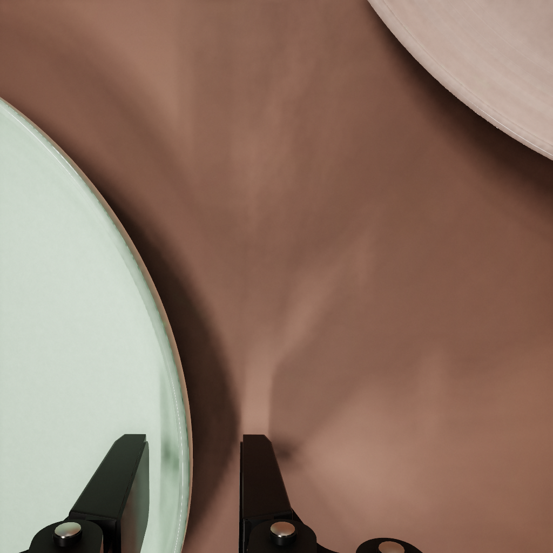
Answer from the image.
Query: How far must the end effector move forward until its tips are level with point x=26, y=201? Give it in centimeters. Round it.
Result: 3 centimeters
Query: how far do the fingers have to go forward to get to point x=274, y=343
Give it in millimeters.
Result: 13 millimeters
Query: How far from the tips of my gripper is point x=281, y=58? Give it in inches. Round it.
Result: 4 inches
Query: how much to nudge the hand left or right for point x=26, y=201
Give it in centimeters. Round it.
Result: Left: 5 centimeters
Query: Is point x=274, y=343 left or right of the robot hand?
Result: Right
